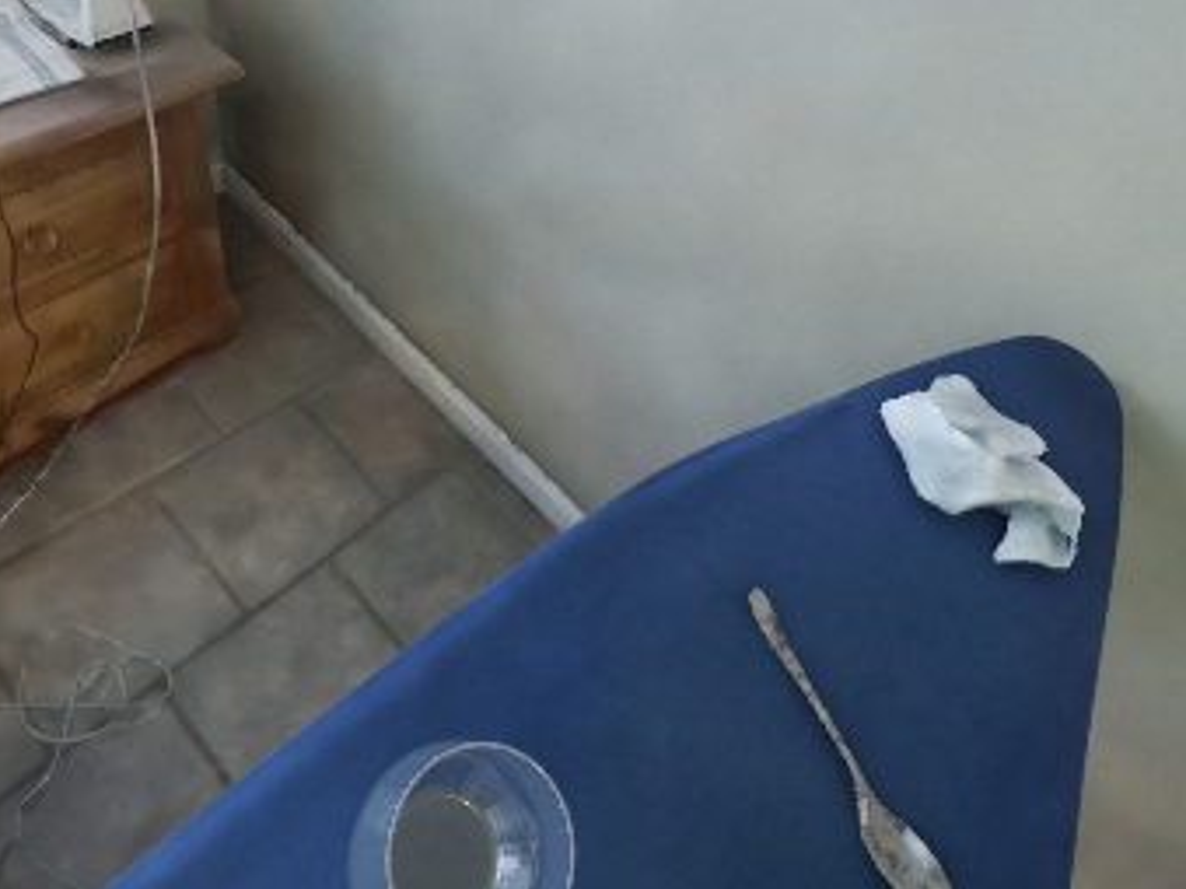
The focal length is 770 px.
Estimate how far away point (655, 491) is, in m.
0.51
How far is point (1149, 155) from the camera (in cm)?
60.7
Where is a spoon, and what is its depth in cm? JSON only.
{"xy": [900, 869], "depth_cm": 40.4}
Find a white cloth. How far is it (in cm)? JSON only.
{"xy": [977, 442], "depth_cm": 52.9}
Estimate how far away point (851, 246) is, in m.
0.82
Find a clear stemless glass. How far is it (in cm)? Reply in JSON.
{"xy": [453, 827], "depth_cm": 36.8}
